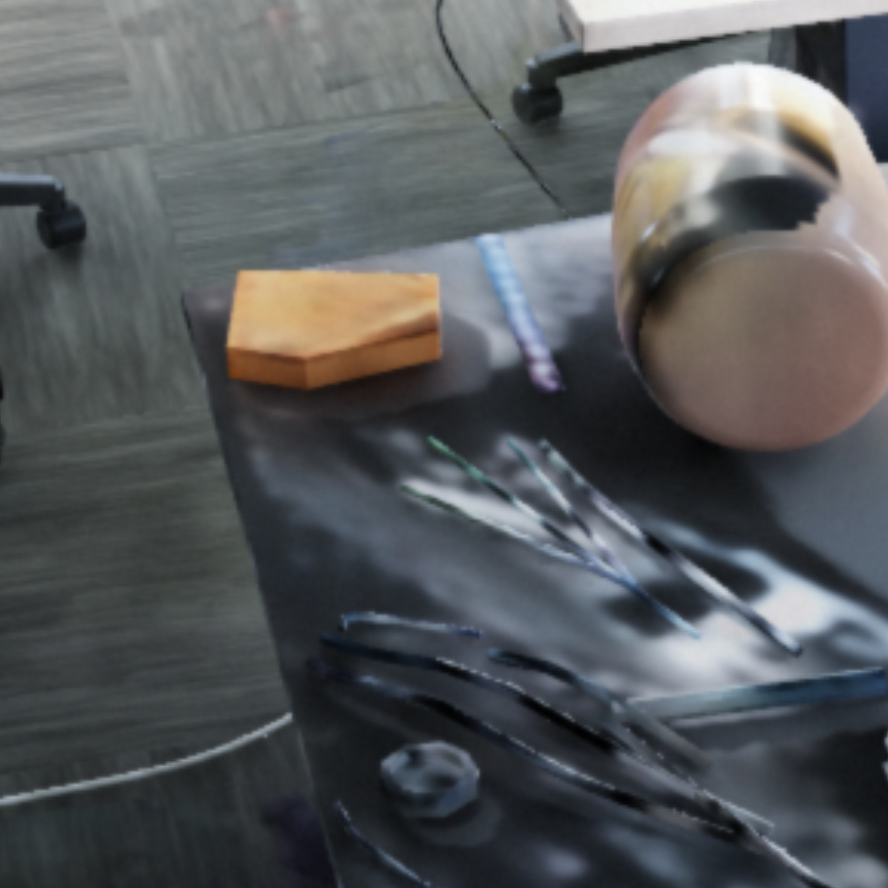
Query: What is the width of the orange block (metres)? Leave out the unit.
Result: 0.2
